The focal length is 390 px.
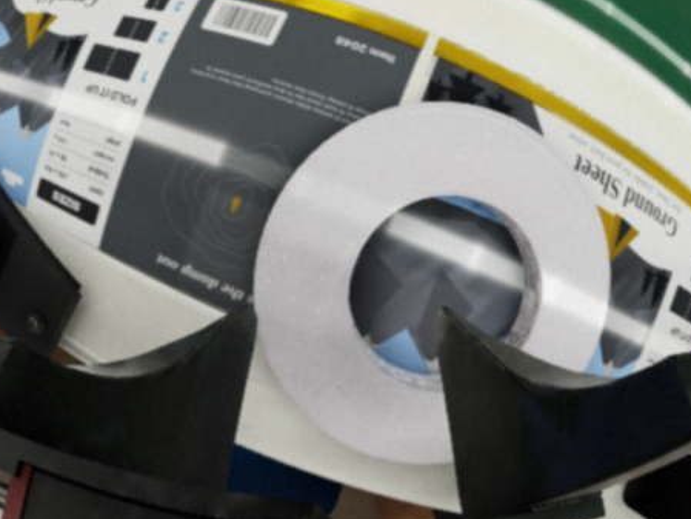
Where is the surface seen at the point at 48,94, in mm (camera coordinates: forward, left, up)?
(204, 213, 118)

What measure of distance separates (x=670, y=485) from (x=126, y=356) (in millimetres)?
400

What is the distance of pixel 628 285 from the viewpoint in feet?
0.69

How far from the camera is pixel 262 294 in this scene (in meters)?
0.19

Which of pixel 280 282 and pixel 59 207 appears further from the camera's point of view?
pixel 59 207

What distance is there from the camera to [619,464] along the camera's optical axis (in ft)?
0.13

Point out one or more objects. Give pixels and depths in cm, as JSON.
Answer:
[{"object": "white ring", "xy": [370, 415], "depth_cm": 19.9}]

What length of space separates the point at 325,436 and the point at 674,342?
26.4 cm

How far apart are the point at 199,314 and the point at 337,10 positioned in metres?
0.20

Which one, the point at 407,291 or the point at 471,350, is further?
the point at 407,291

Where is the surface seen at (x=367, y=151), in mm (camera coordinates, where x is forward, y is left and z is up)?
(185, -11, 53)

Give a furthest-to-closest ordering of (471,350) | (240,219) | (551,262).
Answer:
(240,219) → (551,262) → (471,350)

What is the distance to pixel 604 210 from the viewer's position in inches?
8.11

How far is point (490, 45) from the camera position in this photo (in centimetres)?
19.6

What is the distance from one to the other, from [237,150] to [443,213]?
0.12m

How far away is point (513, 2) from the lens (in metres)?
0.19

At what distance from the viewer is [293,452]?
0.23 metres

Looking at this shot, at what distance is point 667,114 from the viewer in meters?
0.20
